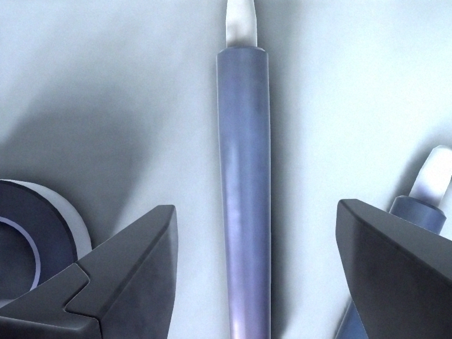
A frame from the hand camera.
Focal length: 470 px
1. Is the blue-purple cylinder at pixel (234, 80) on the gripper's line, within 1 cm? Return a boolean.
False
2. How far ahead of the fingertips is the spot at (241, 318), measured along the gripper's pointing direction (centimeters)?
1.9 cm
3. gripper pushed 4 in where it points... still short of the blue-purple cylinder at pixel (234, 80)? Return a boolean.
False
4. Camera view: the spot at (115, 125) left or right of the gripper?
Left
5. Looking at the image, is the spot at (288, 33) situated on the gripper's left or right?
Right
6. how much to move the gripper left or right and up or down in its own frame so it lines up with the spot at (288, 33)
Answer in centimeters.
Right by 1.6 cm / up by 3.5 cm
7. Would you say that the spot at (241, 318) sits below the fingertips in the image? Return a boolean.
True
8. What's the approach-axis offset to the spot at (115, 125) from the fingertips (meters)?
0.054 m
